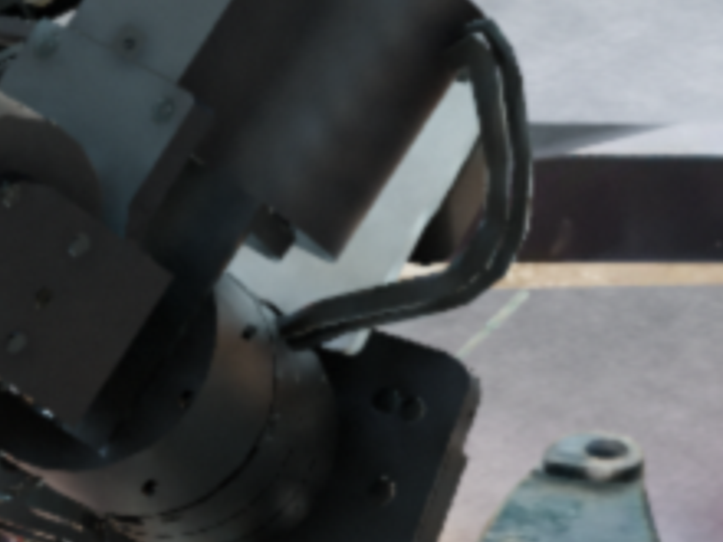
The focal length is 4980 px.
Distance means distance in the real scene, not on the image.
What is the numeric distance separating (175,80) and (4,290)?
6.4 cm

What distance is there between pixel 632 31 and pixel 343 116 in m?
1.233

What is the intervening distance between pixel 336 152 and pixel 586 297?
2154 millimetres

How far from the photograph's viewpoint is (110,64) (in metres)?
0.977

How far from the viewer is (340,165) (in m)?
0.987

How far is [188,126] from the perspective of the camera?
0.961 metres

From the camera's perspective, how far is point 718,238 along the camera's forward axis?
2094 mm

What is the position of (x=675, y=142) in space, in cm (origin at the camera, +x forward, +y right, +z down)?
(209.4, 13.2, -5.4)

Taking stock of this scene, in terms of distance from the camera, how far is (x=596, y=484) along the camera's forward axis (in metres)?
1.394

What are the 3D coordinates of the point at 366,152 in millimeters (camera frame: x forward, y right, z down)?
(990, 1, -24)

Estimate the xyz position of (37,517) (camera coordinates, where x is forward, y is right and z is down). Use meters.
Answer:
(1.085, -0.070, 0.054)

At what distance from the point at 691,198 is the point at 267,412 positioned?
108.0 centimetres

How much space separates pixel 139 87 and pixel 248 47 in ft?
0.075

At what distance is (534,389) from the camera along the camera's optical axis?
119.05 inches

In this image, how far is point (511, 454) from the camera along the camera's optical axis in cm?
295.0

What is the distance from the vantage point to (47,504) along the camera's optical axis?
1.037 m

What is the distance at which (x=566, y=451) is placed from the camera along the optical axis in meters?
1.401
